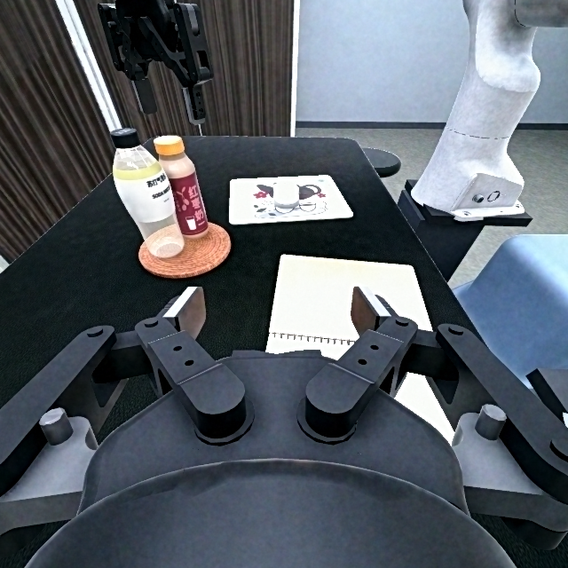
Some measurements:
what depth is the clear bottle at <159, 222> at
Close to 38.0 centimetres.
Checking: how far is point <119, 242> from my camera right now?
The camera is 48.0 centimetres from point <119, 242>.
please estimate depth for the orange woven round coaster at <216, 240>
Roughly 47.3 centimetres from the viewpoint.
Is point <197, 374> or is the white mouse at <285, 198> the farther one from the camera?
It's the white mouse at <285, 198>.
